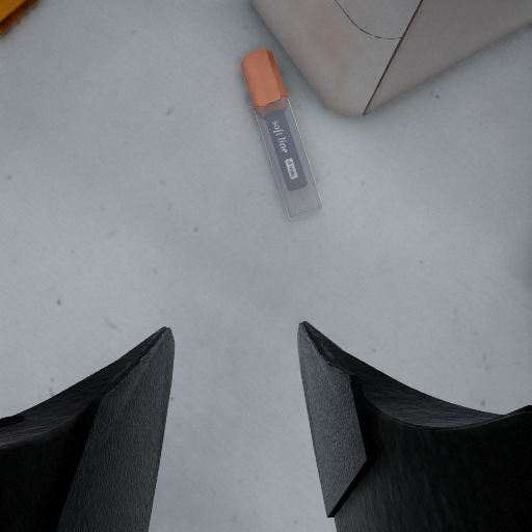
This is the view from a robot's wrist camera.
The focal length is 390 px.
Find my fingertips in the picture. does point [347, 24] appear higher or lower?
In the picture, point [347, 24] appears higher than the fingertips.
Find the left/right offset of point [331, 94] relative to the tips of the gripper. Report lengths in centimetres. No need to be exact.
From here, 7 centimetres right.
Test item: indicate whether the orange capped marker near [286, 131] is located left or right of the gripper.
Right, judging by the image.
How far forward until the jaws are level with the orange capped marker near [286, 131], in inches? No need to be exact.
The orange capped marker near [286, 131]: 6 inches.
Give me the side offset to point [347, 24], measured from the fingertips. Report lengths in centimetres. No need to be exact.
Should be 7 centimetres right.
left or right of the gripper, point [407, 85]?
I'm going with right.
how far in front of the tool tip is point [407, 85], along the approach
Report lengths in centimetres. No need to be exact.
Around 19 centimetres to go.
